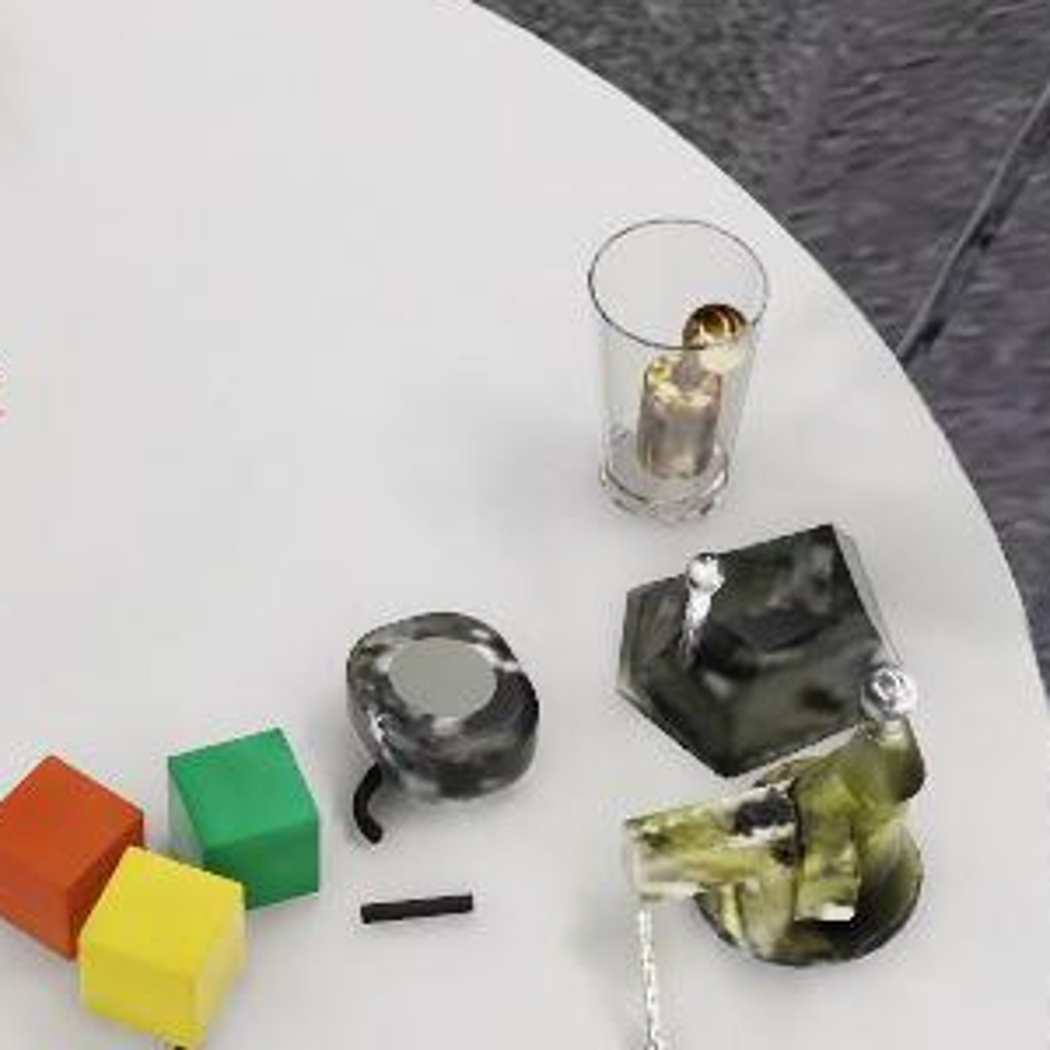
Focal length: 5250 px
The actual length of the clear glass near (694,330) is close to 13 cm.
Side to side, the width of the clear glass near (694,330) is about 7 cm.
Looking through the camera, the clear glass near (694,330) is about 221 cm away.
